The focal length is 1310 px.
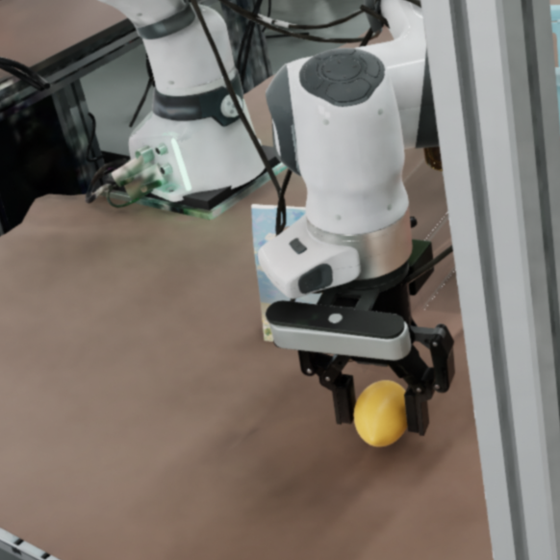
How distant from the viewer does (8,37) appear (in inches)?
105.22

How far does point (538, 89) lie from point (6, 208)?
2263 millimetres

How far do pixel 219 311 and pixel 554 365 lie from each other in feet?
3.072

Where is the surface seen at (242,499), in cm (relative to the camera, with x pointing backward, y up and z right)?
(-122.3, -20.6, -3.5)

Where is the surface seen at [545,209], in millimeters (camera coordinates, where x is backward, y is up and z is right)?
(-580, 31, 117)

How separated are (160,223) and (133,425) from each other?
0.472 metres

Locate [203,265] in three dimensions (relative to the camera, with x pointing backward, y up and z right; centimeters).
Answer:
(-164.7, 1.9, -9.6)

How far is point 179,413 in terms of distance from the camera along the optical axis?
136.7cm

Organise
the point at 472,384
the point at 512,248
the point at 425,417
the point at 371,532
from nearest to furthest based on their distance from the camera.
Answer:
the point at 512,248, the point at 472,384, the point at 371,532, the point at 425,417

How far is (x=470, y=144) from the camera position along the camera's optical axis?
1.842 feet

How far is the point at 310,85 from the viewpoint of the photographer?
3.396 feet

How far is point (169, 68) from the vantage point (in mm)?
1720

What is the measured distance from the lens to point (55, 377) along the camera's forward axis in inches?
58.04

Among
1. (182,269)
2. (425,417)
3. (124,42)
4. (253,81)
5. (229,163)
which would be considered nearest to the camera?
(425,417)

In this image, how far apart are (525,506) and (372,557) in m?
0.493

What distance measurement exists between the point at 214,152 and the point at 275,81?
0.640 m

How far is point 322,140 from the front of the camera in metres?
1.038

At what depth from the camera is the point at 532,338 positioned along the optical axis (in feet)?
1.937

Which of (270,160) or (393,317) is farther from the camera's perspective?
(270,160)

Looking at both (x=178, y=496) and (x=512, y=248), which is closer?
(x=512, y=248)

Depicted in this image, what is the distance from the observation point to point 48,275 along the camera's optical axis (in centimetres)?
169.9

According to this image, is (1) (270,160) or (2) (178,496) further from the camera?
(1) (270,160)

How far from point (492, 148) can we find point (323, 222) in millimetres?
538
